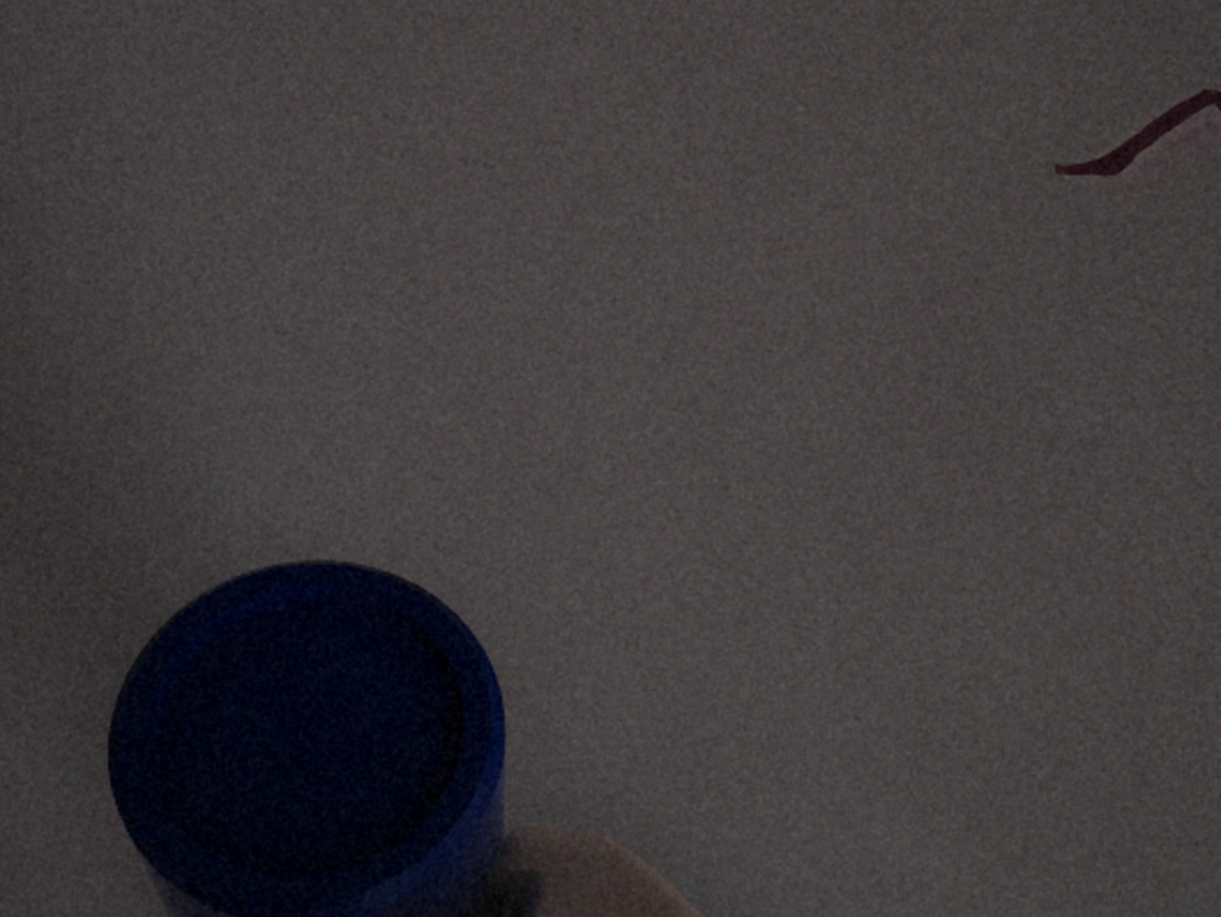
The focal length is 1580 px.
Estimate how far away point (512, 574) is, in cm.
13.3
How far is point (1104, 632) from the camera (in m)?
0.13
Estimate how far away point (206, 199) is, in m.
0.16
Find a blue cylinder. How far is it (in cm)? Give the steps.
Location: (300, 770)
Edges: (115, 799), (504, 799)
Size in pixels = 504 − 115 = 389 px
Real size ≈ 1.6 cm
Depth = focal length × real size / size in pixels = 1580 × 1.6 / 389 = 6.5 cm
